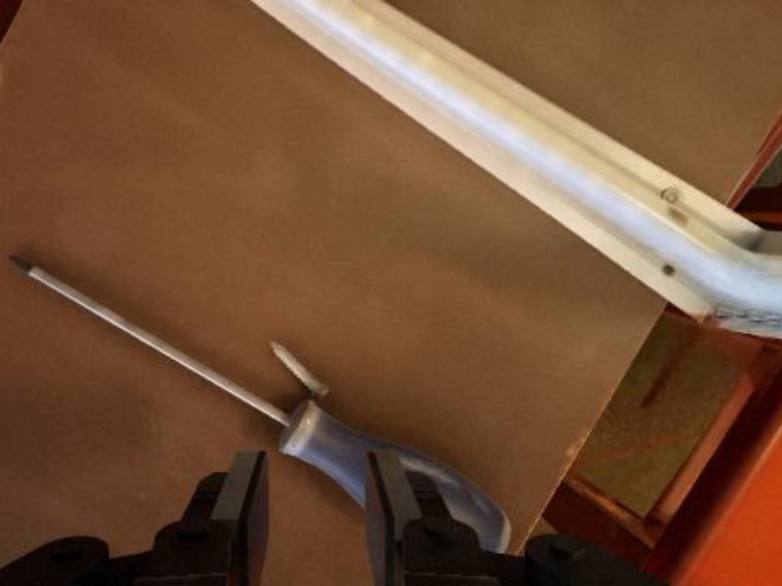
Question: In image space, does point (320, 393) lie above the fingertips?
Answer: Yes.

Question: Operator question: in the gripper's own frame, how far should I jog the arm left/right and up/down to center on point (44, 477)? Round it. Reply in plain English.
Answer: In the gripper's frame, pointing the fingers straight at point (44, 477) calls for a shift of 9 centimeters to the left and 2 centimeters down.

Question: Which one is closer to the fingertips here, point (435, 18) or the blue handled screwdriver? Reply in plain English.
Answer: Between the blue handled screwdriver and point (435, 18), the end-of-arm tool is nearest to the blue handled screwdriver.

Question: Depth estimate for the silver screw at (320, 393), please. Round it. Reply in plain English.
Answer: The depth at the silver screw at (320, 393) is 22 centimeters.

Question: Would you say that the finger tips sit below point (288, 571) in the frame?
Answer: No.

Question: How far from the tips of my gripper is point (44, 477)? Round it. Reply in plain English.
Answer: Point (44, 477) is located 11 centimeters from the end effector's fingertips.

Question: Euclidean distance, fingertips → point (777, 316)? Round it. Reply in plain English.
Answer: The gap from the gripper tips to point (777, 316) is around 17 centimeters.

